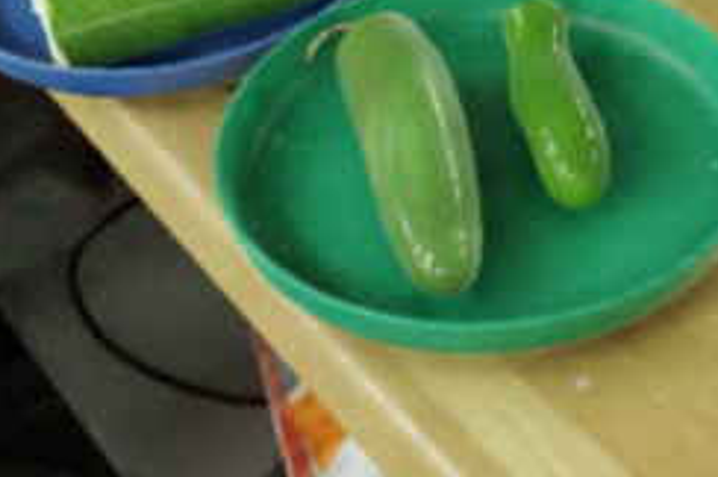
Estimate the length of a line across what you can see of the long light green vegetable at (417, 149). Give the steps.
Real size ≈ 3.7 cm
Edges: (367, 173), (467, 126)
Size in the image = √((467 − 367)² + (173 − 126)²) = 110 px
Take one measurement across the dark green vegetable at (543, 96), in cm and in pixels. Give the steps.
Real size ≈ 2.6 cm
Edges: (512, 105), (585, 85)
Size in the image = √((585 − 512)² + (105 − 85)²) = 76 px
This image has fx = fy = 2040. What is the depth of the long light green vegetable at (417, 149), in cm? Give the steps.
Depth = focal length × real size / size in the image = 2040 × 3.7 / 110 = 68.6 cm
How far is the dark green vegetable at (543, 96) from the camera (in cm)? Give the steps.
Depth = focal length × real size / size in the image = 2040 × 2.6 / 76 = 69.8 cm
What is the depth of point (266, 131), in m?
0.73
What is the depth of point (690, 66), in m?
0.73
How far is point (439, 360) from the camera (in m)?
0.64
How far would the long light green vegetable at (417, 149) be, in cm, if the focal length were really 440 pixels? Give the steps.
Depth = focal length × real size / size in the image = 440 × 3.7 / 110 = 14.8 cm
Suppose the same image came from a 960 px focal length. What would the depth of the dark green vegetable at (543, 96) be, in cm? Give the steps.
Depth = focal length × real size / size in the image = 960 × 2.6 / 76 = 32.8 cm
